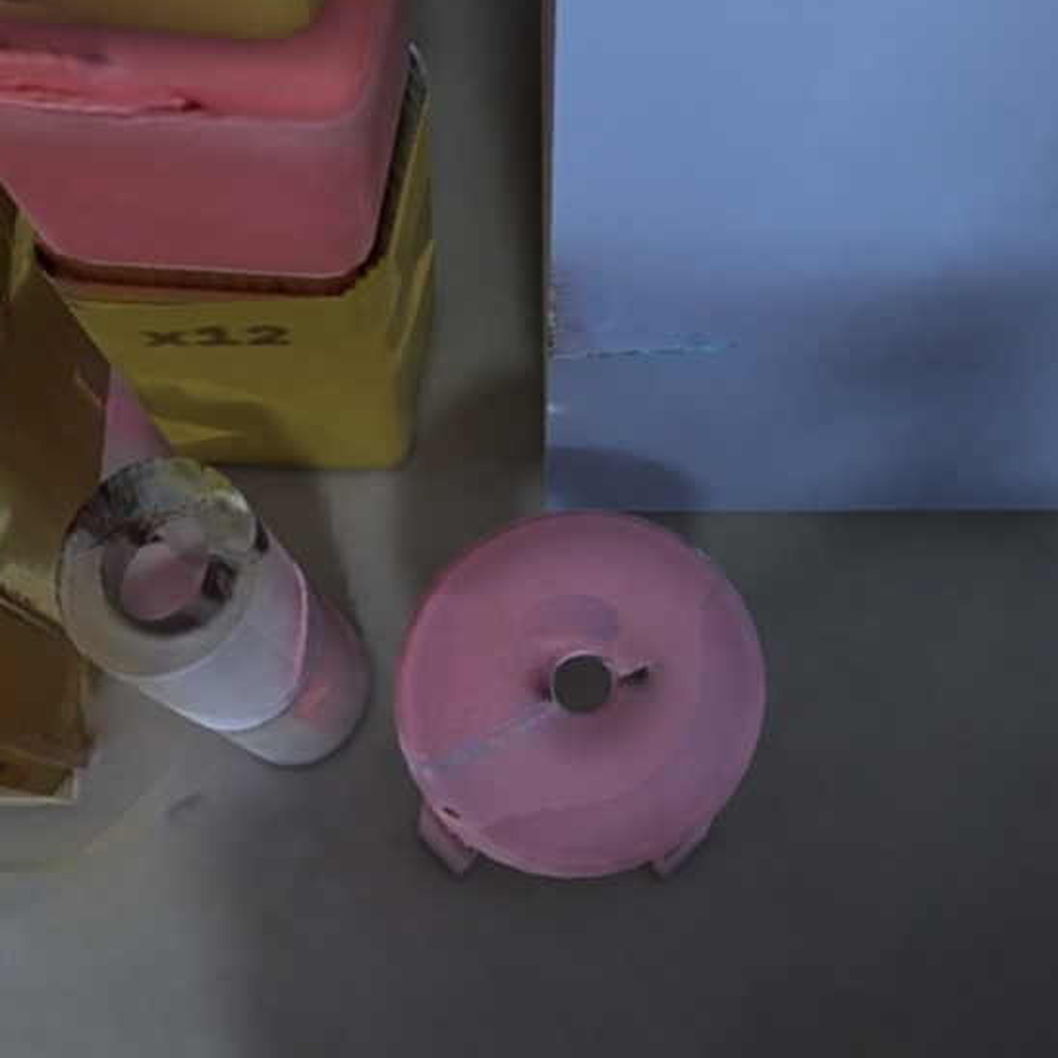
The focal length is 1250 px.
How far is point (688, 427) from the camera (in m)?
0.866
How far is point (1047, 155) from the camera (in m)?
0.561
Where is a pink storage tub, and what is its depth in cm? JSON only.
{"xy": [74, 157], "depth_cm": 57.0}
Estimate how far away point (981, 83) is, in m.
0.510
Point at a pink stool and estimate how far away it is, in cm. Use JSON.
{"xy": [576, 769], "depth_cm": 73.9}
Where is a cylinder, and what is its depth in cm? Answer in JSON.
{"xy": [304, 738], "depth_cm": 89.3}
